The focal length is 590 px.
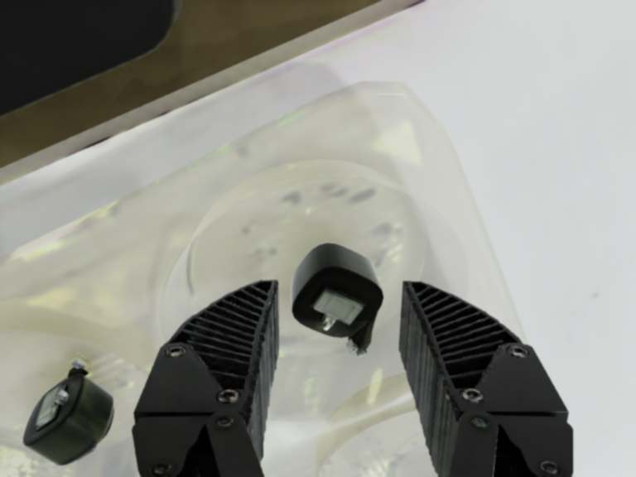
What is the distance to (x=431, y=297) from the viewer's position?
0.600 feet

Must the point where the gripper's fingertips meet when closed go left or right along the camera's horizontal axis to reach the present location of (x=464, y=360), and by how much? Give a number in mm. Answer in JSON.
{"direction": "right", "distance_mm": 30}

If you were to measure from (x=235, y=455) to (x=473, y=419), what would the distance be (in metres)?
0.050

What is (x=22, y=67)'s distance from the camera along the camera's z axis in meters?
0.722

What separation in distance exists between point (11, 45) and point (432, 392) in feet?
2.411

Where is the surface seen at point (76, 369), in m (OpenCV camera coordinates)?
(-0.100, 0.054, 0.246)

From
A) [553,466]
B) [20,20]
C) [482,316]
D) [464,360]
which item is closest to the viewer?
[553,466]

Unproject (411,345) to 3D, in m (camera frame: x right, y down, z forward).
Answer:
(0.028, 0.033, 0.180)

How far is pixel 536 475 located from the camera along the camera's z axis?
11.2 cm

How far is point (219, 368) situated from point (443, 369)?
0.056 m

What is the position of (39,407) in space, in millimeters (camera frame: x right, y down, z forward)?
(-115, 70, 245)

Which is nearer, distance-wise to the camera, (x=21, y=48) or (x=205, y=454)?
(x=205, y=454)

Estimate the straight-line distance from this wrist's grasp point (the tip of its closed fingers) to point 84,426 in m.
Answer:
0.113

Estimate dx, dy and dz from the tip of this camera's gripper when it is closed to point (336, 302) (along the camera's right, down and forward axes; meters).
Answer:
(-0.001, -0.003, 0.013)

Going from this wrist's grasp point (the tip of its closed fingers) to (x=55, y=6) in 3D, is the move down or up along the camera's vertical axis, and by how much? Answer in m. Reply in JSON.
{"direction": "up", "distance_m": 0.296}

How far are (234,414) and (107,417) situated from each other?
136 mm

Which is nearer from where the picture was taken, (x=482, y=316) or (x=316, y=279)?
(x=482, y=316)

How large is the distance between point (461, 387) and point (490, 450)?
0.092 ft

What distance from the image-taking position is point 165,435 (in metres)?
0.122

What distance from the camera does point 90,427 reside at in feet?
0.760

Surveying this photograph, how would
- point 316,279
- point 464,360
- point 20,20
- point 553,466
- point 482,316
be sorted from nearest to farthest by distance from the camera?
point 553,466 < point 464,360 < point 482,316 < point 316,279 < point 20,20

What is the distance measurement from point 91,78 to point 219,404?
28.20 inches

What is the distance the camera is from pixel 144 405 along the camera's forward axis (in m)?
0.131

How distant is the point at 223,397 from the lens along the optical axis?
133mm

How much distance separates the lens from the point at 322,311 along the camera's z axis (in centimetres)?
21.3

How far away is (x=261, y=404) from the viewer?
0.148m
